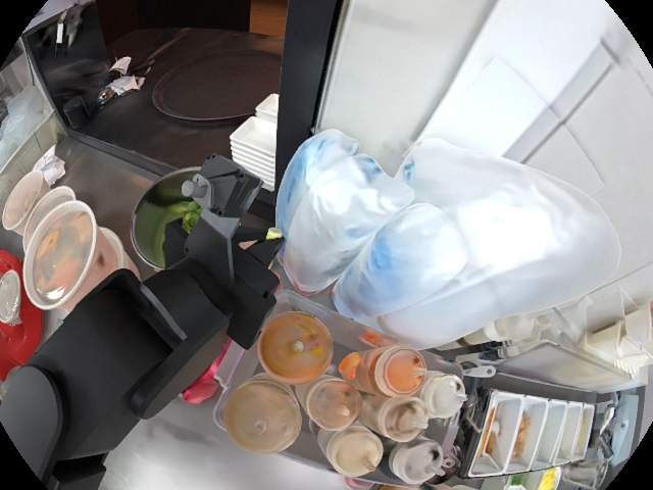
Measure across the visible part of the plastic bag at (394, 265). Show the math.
Real size ≈ 6.4 cm
Opposite edges: (372, 237), (421, 299)
Apparent size = √((421 − 372)² + (299 − 237)²) = 79 px
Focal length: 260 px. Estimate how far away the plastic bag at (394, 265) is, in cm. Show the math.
Depth = focal length × real size / apparent size = 260 × 6.4 / 79 = 21.1 cm
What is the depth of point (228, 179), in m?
0.112
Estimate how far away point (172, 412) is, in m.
0.265
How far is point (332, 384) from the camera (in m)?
0.200
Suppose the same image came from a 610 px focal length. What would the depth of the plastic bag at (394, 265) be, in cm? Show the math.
Depth = focal length × real size / apparent size = 610 × 6.4 / 79 = 49.4 cm
